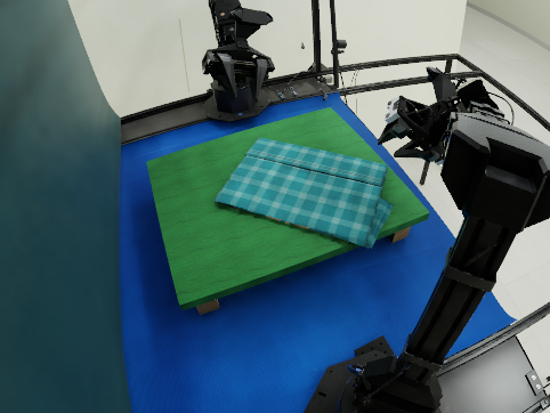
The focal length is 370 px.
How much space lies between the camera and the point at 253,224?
2.225 feet

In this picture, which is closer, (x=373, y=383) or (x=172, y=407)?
(x=373, y=383)

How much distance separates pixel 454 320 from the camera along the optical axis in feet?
0.957

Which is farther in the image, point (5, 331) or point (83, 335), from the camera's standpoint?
point (83, 335)

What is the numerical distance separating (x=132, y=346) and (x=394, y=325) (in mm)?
479

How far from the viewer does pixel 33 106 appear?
1.694 ft

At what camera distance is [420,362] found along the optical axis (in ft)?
1.042

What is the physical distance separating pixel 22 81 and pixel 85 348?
451 millimetres

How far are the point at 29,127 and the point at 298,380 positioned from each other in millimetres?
605

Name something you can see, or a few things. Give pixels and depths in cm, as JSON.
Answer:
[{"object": "board", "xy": [224, 244], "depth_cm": 64.9}]

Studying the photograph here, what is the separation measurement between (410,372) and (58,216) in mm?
560

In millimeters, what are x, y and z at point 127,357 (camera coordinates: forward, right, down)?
(588, -267, 274)

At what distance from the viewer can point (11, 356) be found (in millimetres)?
294

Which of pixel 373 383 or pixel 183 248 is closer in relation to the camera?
pixel 373 383

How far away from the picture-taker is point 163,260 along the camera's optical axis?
0.739m

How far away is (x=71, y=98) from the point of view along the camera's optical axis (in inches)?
28.59

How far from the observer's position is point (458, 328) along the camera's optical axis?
0.286 m

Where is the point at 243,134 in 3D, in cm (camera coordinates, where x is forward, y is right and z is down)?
(88.2, -7.5, -17.8)
